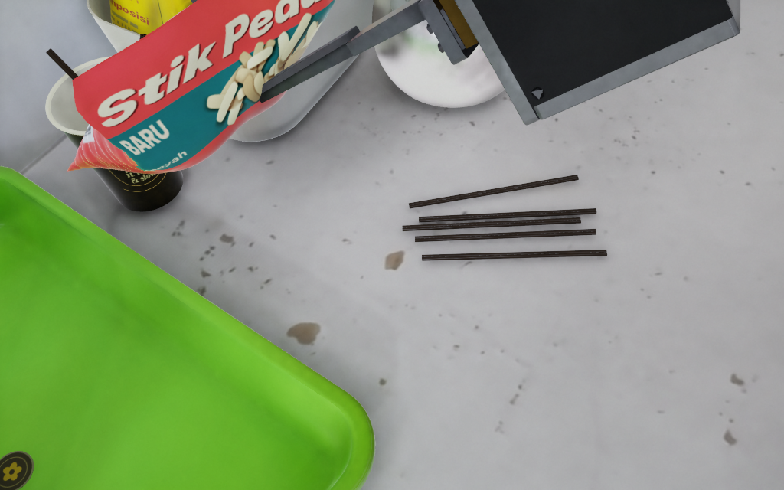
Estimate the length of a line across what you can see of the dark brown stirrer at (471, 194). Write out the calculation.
Physical span ≈ 12.1 cm
Endpoints: (408, 205), (578, 177)
Span in the image = √((578 − 408)² + (205 − 177)²) = 172 px
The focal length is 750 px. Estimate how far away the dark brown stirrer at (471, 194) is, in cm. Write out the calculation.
Distance = focal length × physical span / span in the image = 750 × 12.1 / 172 = 52.8 cm
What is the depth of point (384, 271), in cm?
50.4
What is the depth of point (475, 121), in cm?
57.8
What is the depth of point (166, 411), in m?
0.452
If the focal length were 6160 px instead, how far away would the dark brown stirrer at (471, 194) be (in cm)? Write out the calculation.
Distance = focal length × physical span / span in the image = 6160 × 12.1 / 172 = 433.3 cm
